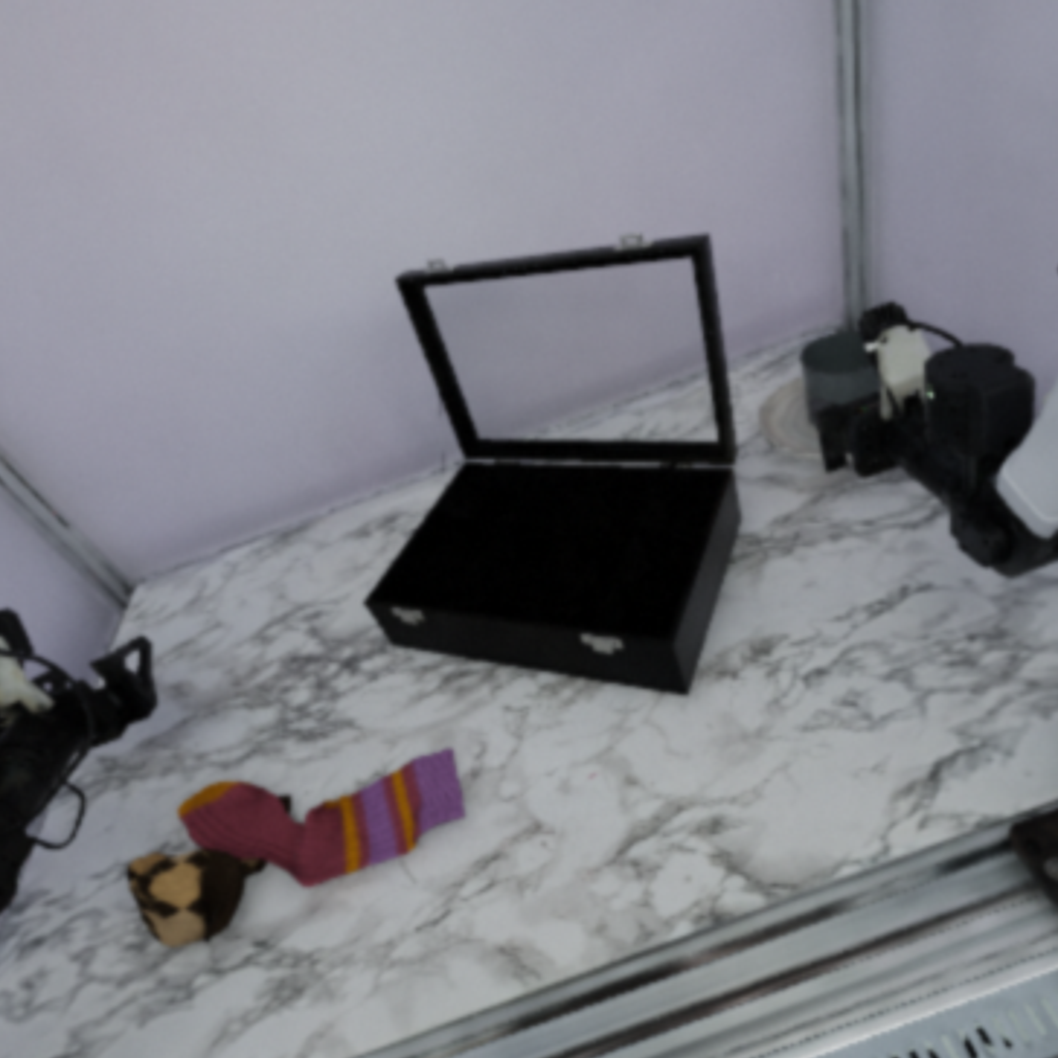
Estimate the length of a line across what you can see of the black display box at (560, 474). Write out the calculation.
Real size: about 42.3 cm
Edges: (541, 671), (583, 250)
Size in the image = sqrt((583 - 541)^2 + (671 - 250)^2) = 423 px
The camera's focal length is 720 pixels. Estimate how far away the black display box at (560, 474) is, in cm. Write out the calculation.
Distance = focal length * real size / size in the image = 720 * 42.3 / 423 = 72.0 cm
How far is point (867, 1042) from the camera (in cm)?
45.0
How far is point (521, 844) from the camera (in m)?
0.608
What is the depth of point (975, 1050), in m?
0.434
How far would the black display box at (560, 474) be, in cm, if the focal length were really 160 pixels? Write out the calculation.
Distance = focal length * real size / size in the image = 160 * 42.3 / 423 = 16.0 cm
